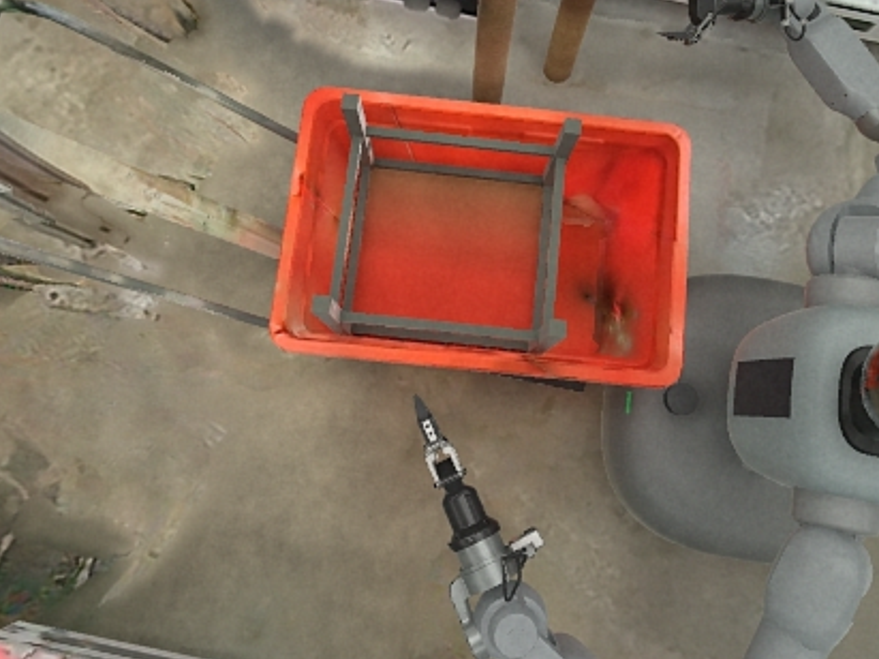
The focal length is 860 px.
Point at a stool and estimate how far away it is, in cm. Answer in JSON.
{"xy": [473, 281], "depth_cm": 163.3}
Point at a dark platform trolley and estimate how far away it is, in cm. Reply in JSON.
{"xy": [18, 5], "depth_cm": 115.6}
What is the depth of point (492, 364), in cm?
141.8
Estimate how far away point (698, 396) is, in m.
1.61
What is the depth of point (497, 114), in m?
1.52
